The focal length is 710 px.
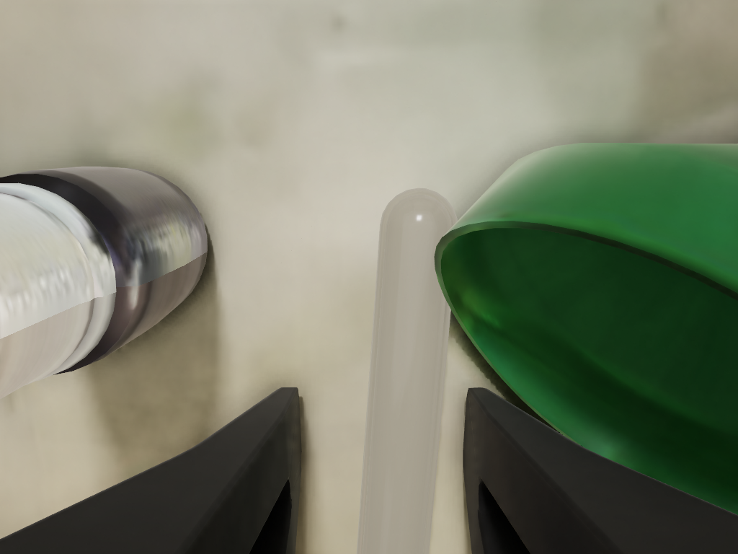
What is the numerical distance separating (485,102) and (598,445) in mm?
52

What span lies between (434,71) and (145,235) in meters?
0.049

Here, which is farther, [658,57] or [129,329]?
[658,57]

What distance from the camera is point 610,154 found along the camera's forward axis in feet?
0.232

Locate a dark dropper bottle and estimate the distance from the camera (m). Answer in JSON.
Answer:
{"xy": [146, 247], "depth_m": 0.077}

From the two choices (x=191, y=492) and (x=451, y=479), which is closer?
(x=191, y=492)

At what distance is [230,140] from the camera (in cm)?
10.4

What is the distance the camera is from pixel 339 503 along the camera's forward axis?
0.113 metres

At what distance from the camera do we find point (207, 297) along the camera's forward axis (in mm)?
108

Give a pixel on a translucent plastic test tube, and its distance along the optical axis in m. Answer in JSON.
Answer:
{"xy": [401, 332], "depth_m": 0.097}

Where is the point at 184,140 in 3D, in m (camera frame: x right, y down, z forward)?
(-0.027, -0.020, 0.104)

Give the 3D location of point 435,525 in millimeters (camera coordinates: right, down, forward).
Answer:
(11, 40, 114)

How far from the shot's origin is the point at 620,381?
10.7 centimetres

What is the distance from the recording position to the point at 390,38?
0.335ft

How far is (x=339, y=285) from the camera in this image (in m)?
0.108

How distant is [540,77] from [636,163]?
0.039 meters

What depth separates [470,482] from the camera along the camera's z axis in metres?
0.102

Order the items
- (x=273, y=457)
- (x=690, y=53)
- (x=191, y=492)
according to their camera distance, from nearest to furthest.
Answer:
(x=191, y=492) → (x=273, y=457) → (x=690, y=53)
